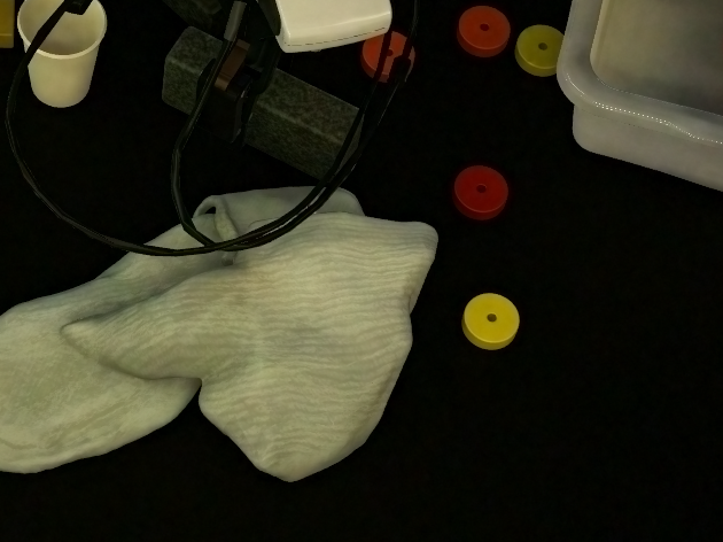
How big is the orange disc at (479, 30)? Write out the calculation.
True span ≈ 3.5 cm
Edge pixels: (458, 25), (509, 37)
Span in the image = sqrt((509 - 458)^2 + (37 - 25)^2) = 52 px
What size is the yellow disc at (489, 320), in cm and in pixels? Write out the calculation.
True span ≈ 3.5 cm
Edge pixels: (464, 308), (515, 334)
Span in the image = sqrt((515 - 464)^2 + (334 - 308)^2) = 57 px
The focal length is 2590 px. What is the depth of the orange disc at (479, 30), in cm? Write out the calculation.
Distance from the camera = focal length * true span / span in the image = 2590 * 3.5 / 52 = 174.3 cm
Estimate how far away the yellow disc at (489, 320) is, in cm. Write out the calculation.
Distance from the camera = focal length * true span / span in the image = 2590 * 3.5 / 57 = 159.0 cm
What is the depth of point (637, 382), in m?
1.602
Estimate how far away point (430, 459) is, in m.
1.563
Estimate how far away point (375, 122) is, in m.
1.519
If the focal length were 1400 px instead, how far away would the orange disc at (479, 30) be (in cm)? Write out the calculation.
Distance from the camera = focal length * true span / span in the image = 1400 * 3.5 / 52 = 94.2 cm
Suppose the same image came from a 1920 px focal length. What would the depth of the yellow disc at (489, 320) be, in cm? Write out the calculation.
Distance from the camera = focal length * true span / span in the image = 1920 * 3.5 / 57 = 117.9 cm
